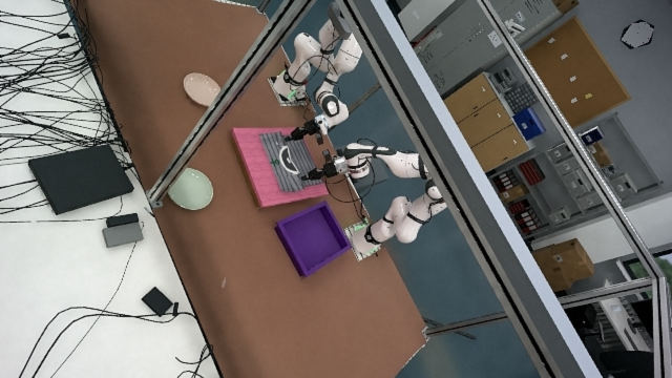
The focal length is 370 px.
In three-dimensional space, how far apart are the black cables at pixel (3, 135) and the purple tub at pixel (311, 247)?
The straight-line distance between the black cables at pixel (3, 135) and the purple tub at pixel (311, 247) is 1.28 m.

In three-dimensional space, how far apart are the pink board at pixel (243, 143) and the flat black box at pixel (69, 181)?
The straight-line distance between the pink board at pixel (243, 143) and the flat black box at pixel (69, 181) is 0.72 m.

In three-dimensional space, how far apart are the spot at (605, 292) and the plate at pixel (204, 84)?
The straight-line distance between the spot at (605, 292) and the plate at pixel (204, 84) is 2.08 m.

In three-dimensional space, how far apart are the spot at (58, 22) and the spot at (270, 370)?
The straight-line distance between the spot at (58, 22) and the spot at (270, 370) is 1.70 m.

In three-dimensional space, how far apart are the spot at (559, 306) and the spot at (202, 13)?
The straight-line distance between the spot at (559, 306) and the spot at (202, 13) is 2.27 m.

